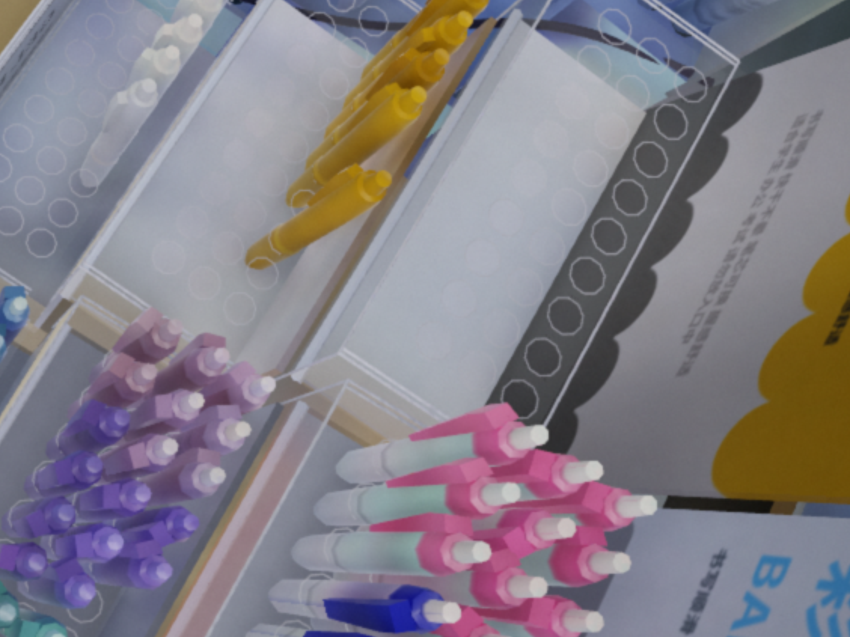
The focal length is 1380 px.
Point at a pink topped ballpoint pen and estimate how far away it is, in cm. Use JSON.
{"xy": [427, 554], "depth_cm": 34.0}
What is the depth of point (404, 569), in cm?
35.9
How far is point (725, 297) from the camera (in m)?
0.40
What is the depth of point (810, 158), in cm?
41.1
